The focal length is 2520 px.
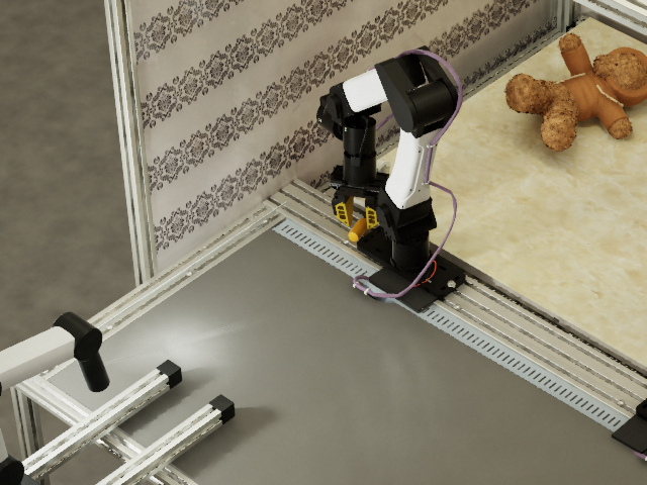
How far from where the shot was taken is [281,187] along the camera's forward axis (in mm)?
4511

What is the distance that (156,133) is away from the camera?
418.5cm

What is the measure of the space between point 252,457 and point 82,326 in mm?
397

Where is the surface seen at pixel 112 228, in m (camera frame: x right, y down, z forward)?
(-0.474, -0.031, 5.668)

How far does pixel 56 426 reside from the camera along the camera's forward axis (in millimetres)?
5186

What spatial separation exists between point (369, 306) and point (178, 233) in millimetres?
360

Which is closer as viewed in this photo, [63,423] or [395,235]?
[395,235]

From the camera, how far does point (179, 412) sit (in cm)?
407.8

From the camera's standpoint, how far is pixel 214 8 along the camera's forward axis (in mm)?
4158

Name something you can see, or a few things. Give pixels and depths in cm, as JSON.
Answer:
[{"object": "brown plush toy", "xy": [564, 104], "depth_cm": 454.5}]

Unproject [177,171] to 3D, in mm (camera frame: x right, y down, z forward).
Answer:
(-247, -121, 4269)

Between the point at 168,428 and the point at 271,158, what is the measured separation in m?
0.62

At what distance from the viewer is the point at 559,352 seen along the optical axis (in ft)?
13.66

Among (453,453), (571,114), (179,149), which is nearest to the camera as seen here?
(453,453)

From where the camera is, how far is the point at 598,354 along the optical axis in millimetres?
4146

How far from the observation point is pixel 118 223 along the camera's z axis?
5.68 meters

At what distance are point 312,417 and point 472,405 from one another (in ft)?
0.85

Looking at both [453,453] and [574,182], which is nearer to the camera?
[453,453]
